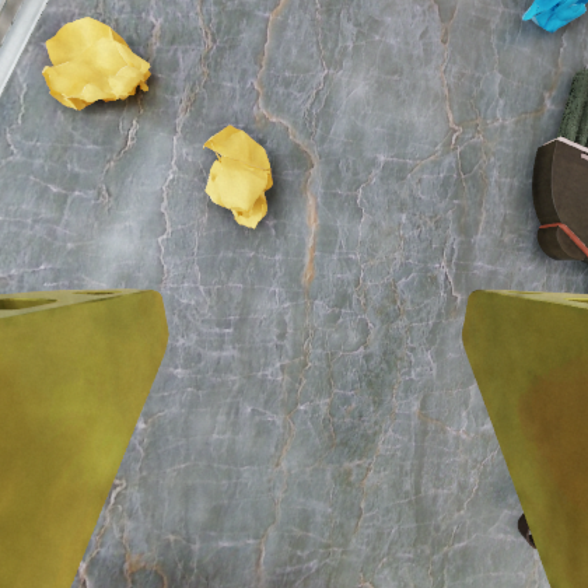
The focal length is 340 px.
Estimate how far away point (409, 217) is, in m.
0.21
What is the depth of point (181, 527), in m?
0.19
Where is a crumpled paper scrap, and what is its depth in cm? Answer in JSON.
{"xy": [251, 179], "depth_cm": 17.5}
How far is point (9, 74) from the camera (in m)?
0.18
